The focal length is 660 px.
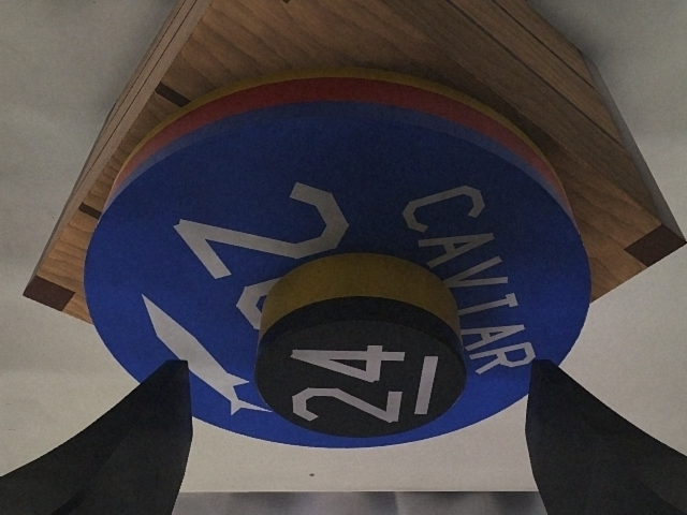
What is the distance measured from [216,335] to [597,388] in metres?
0.30

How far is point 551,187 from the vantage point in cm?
14.3

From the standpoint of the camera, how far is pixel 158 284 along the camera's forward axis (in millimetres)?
160

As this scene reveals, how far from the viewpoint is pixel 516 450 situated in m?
0.45

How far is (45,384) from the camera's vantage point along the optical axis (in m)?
0.40

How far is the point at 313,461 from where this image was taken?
465 millimetres

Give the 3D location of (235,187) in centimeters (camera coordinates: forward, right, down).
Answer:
(13.8, -2.3, -1.5)

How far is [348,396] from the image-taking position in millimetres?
158

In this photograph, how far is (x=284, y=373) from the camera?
5.97 inches

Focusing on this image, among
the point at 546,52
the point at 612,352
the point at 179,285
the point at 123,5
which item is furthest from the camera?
the point at 612,352

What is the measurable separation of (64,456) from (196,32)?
85 mm

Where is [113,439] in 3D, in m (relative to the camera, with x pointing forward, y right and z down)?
(0.106, -0.037, 0.029)

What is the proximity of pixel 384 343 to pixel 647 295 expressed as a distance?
0.792 ft

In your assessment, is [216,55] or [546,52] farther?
[546,52]

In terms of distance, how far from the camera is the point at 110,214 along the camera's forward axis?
0.14m

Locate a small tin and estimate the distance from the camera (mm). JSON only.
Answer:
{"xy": [348, 318], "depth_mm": 138}

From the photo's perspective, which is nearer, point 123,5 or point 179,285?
point 179,285

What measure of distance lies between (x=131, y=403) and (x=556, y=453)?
3.18 inches
